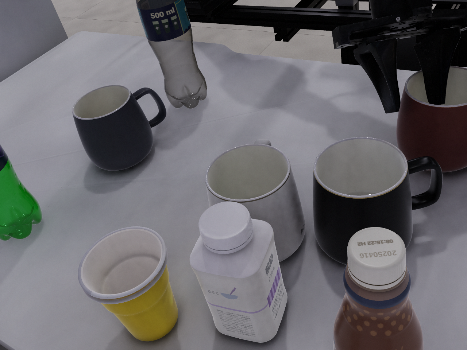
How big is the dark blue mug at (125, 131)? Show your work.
Actual span ≈ 11.3 cm
Opposite edges: (110, 85), (136, 163)
Span in the image = √((136 − 110)² + (163 − 85)²) = 82 px
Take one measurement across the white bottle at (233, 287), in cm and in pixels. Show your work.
Actual span ≈ 6.7 cm
Opposite edges: (205, 297), (281, 272)
Span in the image = √((281 − 205)² + (297 − 272)²) = 80 px
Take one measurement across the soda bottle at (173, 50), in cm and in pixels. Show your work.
Actual span ≈ 5.4 cm
Opposite edges: (156, 56), (193, 45)
Span in the image = √((193 − 156)² + (56 − 45)²) = 39 px
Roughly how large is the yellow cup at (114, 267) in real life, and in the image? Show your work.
Actual span ≈ 7.4 cm
Opposite edges: (83, 289), (161, 237)
Span in the image = √((161 − 83)² + (289 − 237)²) = 94 px
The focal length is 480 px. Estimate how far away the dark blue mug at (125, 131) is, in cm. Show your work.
Distance from the camera = focal length × actual span ÷ span in the image = 480 × 11.3 ÷ 82 = 66.1 cm
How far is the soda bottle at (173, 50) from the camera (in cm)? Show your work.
Distance from the camera = focal length × actual span ÷ span in the image = 480 × 5.4 ÷ 39 = 66.5 cm
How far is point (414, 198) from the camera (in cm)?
46.0
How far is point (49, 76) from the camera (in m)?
0.918
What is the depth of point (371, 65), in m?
0.495
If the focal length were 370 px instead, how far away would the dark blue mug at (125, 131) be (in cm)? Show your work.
Distance from the camera = focal length × actual span ÷ span in the image = 370 × 11.3 ÷ 82 = 51.0 cm
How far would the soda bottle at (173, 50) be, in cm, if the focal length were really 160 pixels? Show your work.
Distance from the camera = focal length × actual span ÷ span in the image = 160 × 5.4 ÷ 39 = 22.2 cm
